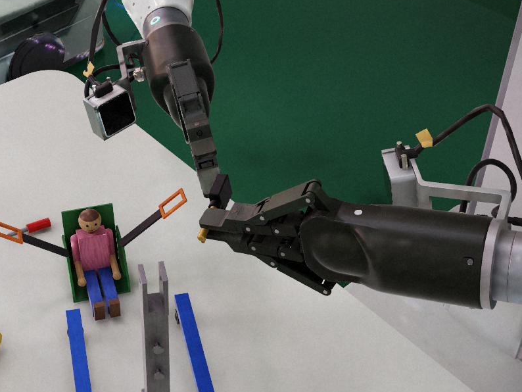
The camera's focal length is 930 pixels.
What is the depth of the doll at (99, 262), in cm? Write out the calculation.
True size ≈ 4.9 cm
Edge pixels: (75, 267), (116, 260)
Size in the image = √((116 − 75)² + (267 − 260)²) = 42 px
Depth = focal length × true size ÷ size in the image = 930 × 4.9 ÷ 42 = 108.5 cm
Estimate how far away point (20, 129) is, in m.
1.37
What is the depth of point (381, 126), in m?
2.62
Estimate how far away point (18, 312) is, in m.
1.09
